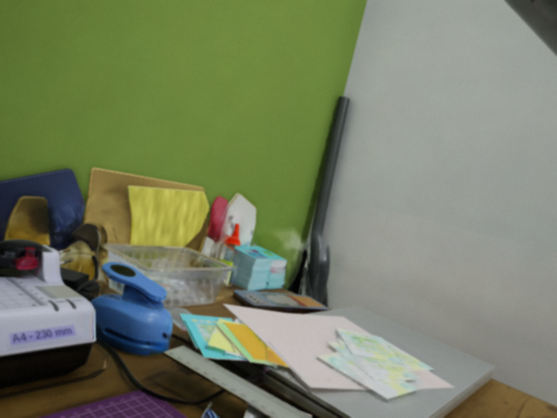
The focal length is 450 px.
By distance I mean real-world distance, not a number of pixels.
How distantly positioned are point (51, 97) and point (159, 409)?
1.278 feet

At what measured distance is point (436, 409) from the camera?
1.465ft

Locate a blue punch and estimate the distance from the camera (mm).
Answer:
(117,326), 456 mm

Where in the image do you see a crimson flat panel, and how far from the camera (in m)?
(216, 210), 0.791 m

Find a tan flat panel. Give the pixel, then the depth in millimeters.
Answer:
(113,204), 636 millimeters

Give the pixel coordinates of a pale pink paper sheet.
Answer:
[300, 343]

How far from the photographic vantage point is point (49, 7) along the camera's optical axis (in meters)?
0.518

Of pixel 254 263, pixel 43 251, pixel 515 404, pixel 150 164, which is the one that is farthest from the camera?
pixel 254 263

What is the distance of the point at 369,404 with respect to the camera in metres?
0.422

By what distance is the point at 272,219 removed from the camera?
36.53 inches

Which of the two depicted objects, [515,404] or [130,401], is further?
[515,404]

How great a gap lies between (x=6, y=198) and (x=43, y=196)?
4.1cm

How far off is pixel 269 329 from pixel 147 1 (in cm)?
46.3

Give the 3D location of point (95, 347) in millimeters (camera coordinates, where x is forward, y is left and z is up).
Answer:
(450, 183, -139)

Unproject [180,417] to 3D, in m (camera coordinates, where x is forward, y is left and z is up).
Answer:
(0.359, 0.078, -0.167)

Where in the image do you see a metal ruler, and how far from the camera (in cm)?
(218, 372), 40.1 cm

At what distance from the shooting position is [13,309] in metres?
0.344

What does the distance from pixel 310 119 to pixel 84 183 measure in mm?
501

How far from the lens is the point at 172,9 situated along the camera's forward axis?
0.641 m

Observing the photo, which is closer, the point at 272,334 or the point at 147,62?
the point at 272,334

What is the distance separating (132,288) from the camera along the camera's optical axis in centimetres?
47.6

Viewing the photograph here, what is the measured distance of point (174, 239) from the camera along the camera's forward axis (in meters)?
0.731
